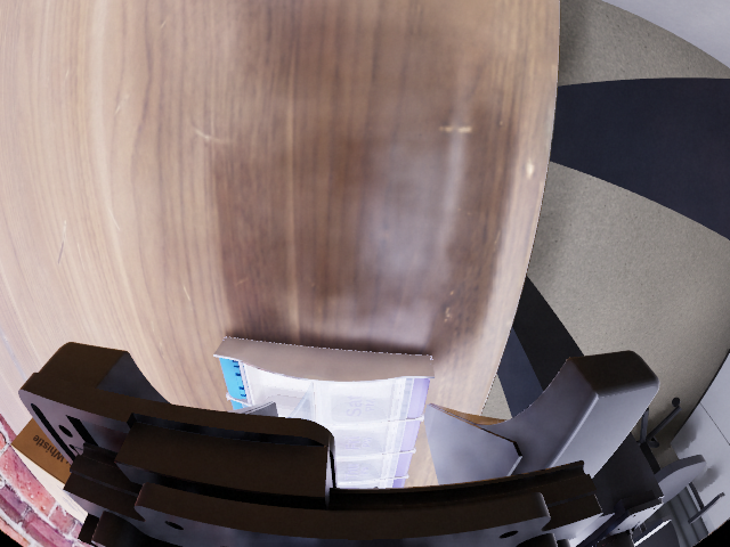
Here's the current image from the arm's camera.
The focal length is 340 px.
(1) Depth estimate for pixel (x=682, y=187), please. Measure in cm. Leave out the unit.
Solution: 22
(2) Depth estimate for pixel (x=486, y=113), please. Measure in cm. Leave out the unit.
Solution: 12
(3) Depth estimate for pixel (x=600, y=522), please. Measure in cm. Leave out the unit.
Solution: 29
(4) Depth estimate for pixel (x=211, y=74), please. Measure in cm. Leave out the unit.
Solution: 12
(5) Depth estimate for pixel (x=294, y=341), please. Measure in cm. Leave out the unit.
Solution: 17
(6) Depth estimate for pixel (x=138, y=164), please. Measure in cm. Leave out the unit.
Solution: 14
